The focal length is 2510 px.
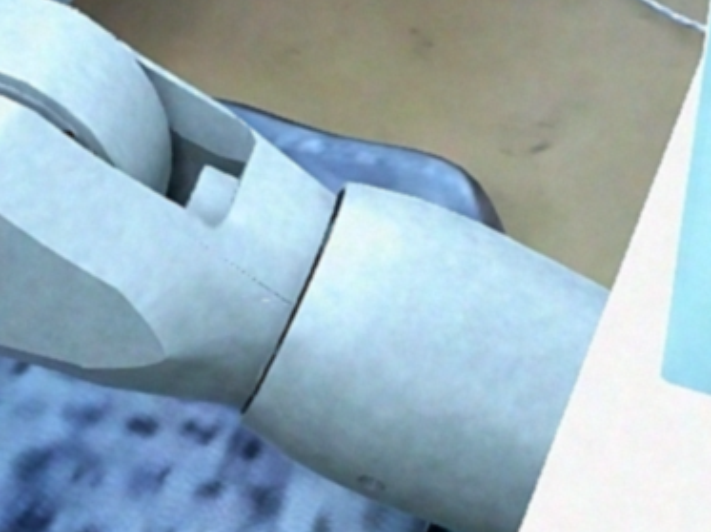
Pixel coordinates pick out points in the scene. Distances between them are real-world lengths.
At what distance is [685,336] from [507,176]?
0.743 metres

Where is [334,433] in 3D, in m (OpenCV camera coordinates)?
(-0.007, 0.057, 0.860)

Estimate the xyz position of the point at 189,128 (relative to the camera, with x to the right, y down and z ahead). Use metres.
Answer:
(-0.059, -0.049, 0.899)

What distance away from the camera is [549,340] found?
33.80 inches

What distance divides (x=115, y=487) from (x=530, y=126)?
31.2cm

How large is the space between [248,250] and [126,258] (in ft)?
0.139

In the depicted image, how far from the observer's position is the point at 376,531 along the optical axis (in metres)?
1.038

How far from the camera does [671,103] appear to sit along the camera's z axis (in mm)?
1250

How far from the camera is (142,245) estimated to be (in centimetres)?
83.6

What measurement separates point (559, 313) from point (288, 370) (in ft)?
0.314

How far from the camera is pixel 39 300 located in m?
0.841

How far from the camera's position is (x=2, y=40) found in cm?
84.5

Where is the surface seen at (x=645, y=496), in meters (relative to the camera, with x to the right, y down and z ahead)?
(0.055, 0.044, 0.474)

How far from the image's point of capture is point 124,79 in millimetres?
870

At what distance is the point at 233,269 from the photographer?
0.847 metres

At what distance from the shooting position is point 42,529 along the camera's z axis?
103.7 centimetres

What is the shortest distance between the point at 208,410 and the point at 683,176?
1.878ft

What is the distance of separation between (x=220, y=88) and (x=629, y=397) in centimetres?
78.6
